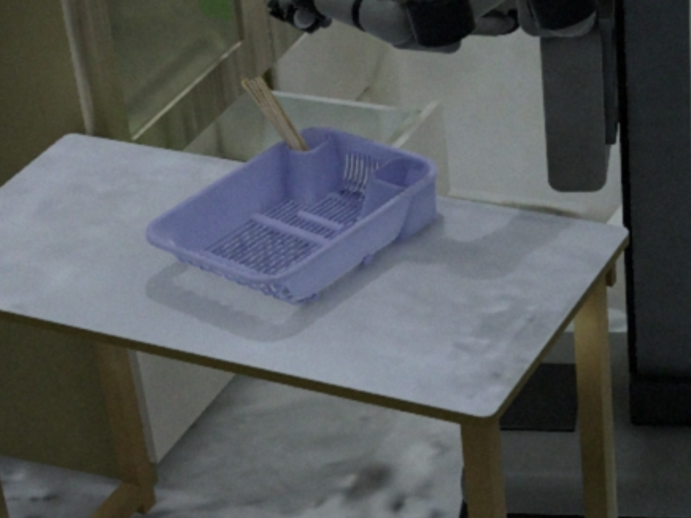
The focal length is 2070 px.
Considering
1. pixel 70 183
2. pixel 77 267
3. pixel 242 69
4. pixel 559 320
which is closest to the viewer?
pixel 559 320

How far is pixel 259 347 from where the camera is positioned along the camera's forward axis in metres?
2.861

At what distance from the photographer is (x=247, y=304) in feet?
9.710

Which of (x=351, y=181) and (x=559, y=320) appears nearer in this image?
(x=559, y=320)

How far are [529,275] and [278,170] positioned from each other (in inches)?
18.23

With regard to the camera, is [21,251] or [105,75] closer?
[21,251]

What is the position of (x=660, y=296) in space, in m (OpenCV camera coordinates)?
(0.520, 0.062, 3.432)

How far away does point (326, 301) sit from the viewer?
294.5 cm

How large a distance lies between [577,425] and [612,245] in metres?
0.646

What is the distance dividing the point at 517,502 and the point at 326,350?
764 millimetres

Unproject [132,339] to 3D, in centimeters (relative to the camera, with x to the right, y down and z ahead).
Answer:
(-30.0, 11.3, 291.2)

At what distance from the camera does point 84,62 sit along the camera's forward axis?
3401 millimetres

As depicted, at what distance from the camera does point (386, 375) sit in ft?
9.090

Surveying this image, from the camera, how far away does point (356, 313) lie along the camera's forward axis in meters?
2.909

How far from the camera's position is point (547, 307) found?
113.10 inches

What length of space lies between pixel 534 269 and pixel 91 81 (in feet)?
2.917

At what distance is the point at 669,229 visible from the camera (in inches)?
132.37
